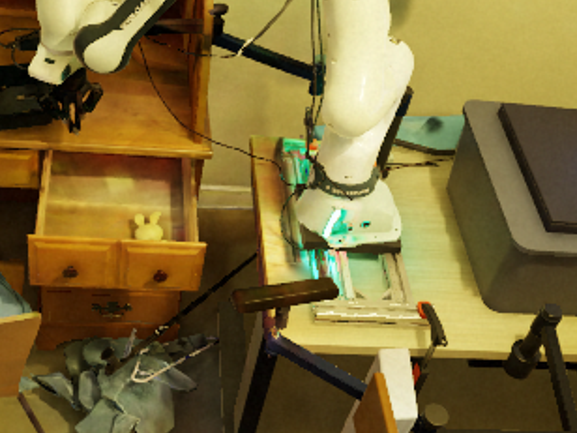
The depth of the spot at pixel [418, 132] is 9.0 feet.
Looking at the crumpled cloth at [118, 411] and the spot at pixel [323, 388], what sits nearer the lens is the crumpled cloth at [118, 411].
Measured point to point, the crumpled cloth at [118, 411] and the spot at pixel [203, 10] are 3.3 feet apart.
